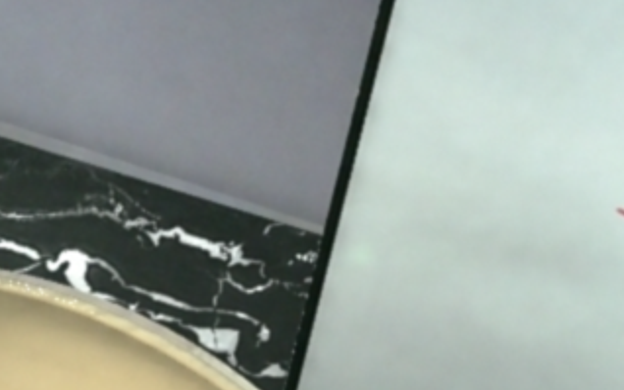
Find the depth of the spot at 369,128.
A. 137.7cm
B. 71.1cm
C. 36.7cm
Answer: B. 71.1cm
What's the z-distance of the spot at 169,326 from the camera?
A. 81.6cm
B. 27.5cm
C. 47.4cm
Answer: A. 81.6cm
Which is the more faraway one, the spot at 283,165 or the spot at 560,38?
A. the spot at 560,38
B. the spot at 283,165
Answer: B. the spot at 283,165
Please determine how far apart the spot at 83,381 and the spot at 193,257 are.
A. 28.0cm
B. 17.3cm
C. 45.2cm
Answer: C. 45.2cm
What depth would a depth sensor at the camera report for the spot at 409,210?
A. 23.0cm
B. 40.5cm
C. 71.6cm
Answer: C. 71.6cm
